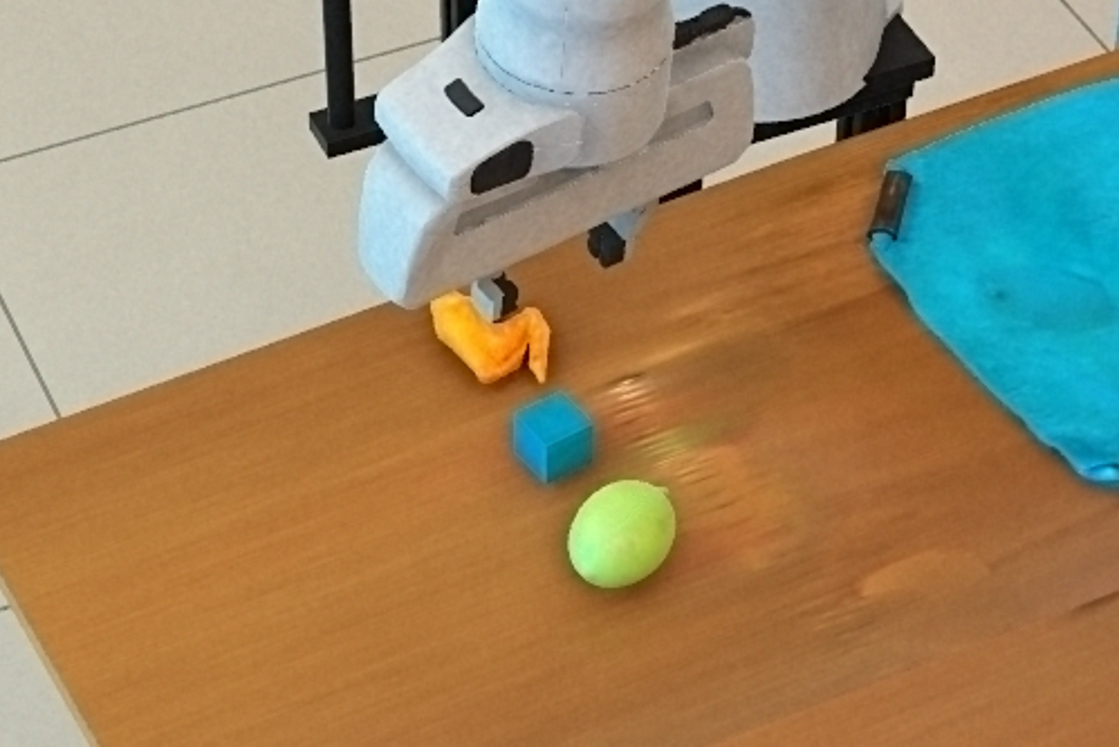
> What distance separates the green lime at (642, 512) from the camera in feet? Number only.
5.6
> How far from the orange chicken wing at (487, 339) is the blue block at (561, 443) in feet? Number only.
0.3
> Tell me if the green lime at (642, 512) is wider than 0.086 feet. True or false?
true
